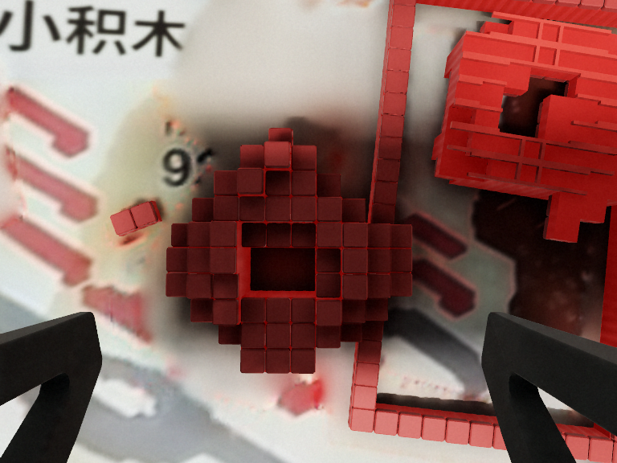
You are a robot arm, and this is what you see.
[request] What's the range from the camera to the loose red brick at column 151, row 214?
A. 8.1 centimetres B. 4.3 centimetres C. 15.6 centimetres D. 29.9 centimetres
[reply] C
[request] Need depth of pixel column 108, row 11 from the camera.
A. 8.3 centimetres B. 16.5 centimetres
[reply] B
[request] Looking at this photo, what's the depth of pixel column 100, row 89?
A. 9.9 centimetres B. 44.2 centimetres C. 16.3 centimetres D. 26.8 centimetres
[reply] C
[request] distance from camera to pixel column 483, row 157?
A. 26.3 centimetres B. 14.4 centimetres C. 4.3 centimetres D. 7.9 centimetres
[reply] B
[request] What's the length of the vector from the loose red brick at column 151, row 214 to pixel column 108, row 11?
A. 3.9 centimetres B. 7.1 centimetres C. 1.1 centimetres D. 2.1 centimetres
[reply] B
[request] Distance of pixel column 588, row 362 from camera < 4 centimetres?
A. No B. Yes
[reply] A
